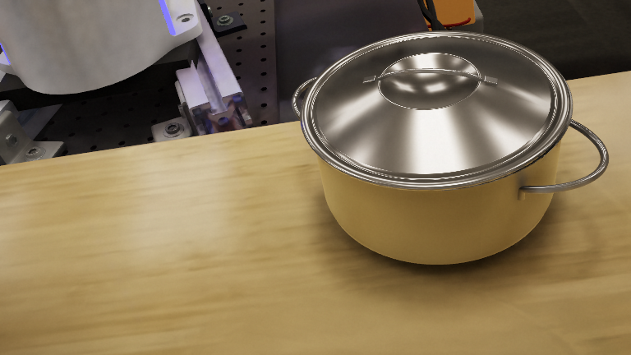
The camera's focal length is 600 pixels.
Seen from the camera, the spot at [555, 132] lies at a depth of 243 mm.
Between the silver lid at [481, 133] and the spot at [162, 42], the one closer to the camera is the silver lid at [481, 133].
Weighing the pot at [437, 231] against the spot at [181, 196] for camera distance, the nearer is the pot at [437, 231].
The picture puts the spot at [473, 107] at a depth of 251 mm.
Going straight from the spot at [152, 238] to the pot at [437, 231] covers 153 mm.
